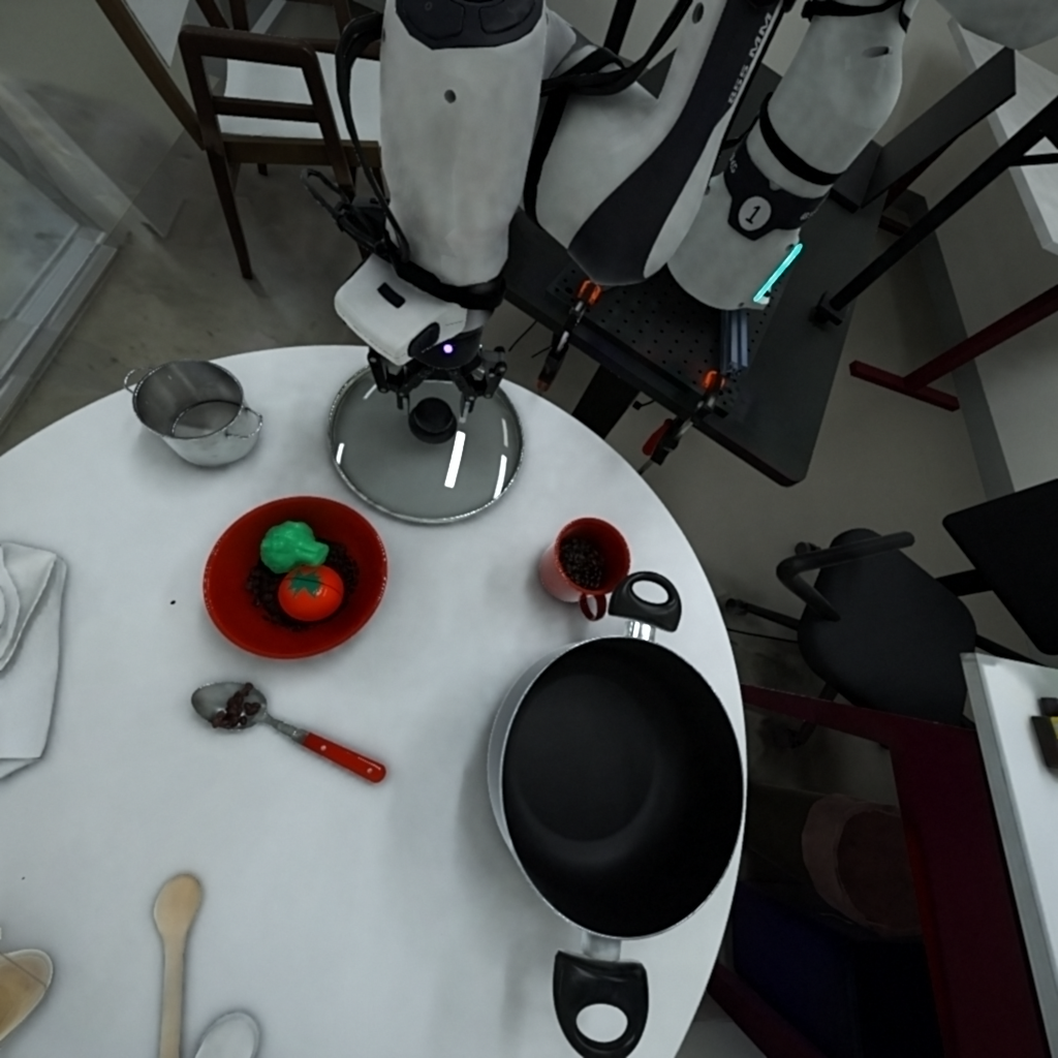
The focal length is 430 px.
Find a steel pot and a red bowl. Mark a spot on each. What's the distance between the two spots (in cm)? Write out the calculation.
Steel pot: at (187, 419), depth ≈ 49.0 cm
Red bowl: at (246, 633), depth ≈ 40.3 cm
Gap across the image ≈ 25.7 cm
Depth gap = 49.0 - 40.3 = 8.7 cm
Distance = √(gap across the image² + depth gap²) = √(25.7² + 8.7²) = 27.1 cm
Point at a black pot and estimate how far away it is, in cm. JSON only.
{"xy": [663, 768], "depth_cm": 49.7}
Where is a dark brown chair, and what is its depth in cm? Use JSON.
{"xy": [272, 97], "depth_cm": 117.8}
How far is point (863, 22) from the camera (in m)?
0.375
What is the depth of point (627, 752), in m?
0.495
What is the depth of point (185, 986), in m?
0.349
